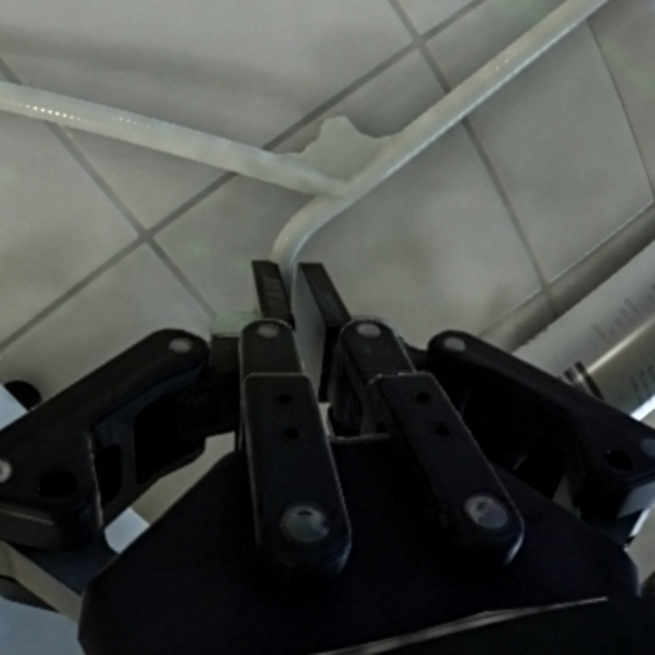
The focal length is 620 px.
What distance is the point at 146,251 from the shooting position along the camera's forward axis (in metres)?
0.199

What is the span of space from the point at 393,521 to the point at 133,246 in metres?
0.142

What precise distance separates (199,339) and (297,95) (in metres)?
0.100

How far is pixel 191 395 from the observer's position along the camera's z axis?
4.66 inches

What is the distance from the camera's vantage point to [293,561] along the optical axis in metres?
0.072

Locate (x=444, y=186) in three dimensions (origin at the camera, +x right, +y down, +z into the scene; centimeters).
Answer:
(4.2, -4.8, 21.2)

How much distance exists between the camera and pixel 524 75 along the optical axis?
0.199 meters

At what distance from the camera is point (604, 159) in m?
0.221

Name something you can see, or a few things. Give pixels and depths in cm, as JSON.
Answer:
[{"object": "white coat hanger", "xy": [322, 170], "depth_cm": 16.2}]

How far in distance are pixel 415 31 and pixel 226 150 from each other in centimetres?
8.1

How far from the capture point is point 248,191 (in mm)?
197

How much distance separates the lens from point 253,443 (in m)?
0.091

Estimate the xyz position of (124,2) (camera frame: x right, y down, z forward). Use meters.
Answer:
(-0.057, -0.097, 0.159)

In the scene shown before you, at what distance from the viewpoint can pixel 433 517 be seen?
3.39 inches
